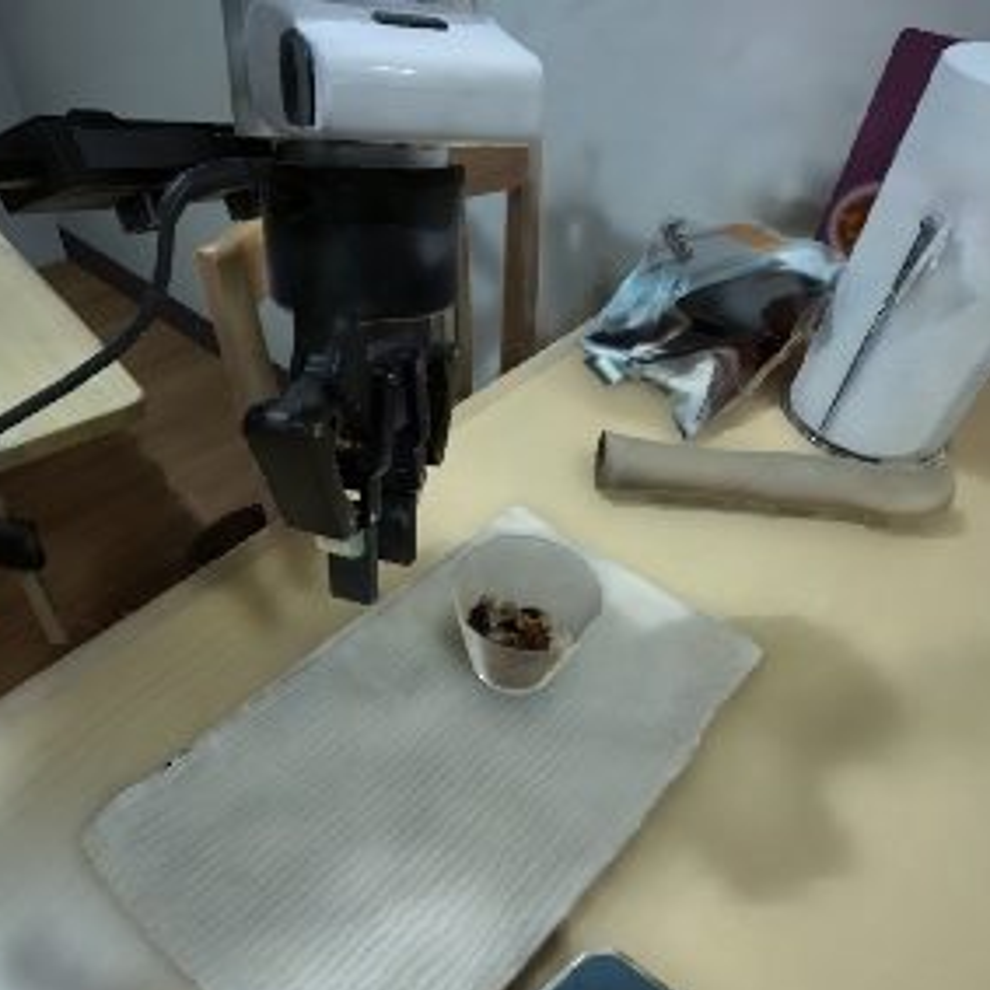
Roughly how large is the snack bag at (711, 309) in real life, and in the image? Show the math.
Real size ≈ 17.0 cm
Edge pixels: (657, 385), (771, 227)
Apparent size = √((771 − 657)² + (385 − 227)²) = 195 px
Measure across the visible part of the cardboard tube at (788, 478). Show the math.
Real size ≈ 28.4 cm
Edge pixels: (594, 459), (954, 496)
Apparent size = √((954 − 594)² + (496 − 459)²) = 362 px
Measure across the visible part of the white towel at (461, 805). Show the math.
Real size ≈ 21.5 cm
Edge pixels: (314, 651), (566, 916)
Apparent size = √((566 − 314)² + (916 − 651)²) = 366 px
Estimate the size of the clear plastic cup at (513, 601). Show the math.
Real size ≈ 9.0 cm
Edge pixels: (465, 553), (569, 657)
Apparent size = √((569 − 465)² + (657 − 553)²) = 147 px
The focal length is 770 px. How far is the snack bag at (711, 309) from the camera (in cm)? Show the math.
Depth = focal length × real size ÷ apparent size = 770 × 17.0 ÷ 195 = 67.1 cm
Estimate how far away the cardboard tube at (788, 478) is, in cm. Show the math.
Depth = focal length × real size ÷ apparent size = 770 × 28.4 ÷ 362 = 60.4 cm
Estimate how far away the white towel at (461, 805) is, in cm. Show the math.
Depth = focal length × real size ÷ apparent size = 770 × 21.5 ÷ 366 = 45.2 cm
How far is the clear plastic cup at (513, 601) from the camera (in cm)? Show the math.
Depth = focal length × real size ÷ apparent size = 770 × 9.0 ÷ 147 = 47.1 cm
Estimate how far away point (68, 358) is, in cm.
67.1
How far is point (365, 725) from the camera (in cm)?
45.4
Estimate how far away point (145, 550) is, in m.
1.568
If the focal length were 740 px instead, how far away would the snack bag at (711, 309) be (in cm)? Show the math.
Depth = focal length × real size ÷ apparent size = 740 × 17.0 ÷ 195 = 64.5 cm
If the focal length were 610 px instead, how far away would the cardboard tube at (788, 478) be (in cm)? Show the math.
Depth = focal length × real size ÷ apparent size = 610 × 28.4 ÷ 362 = 47.9 cm
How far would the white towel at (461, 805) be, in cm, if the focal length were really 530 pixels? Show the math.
Depth = focal length × real size ÷ apparent size = 530 × 21.5 ÷ 366 = 31.1 cm
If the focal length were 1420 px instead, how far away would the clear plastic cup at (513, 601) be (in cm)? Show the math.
Depth = focal length × real size ÷ apparent size = 1420 × 9.0 ÷ 147 = 86.9 cm
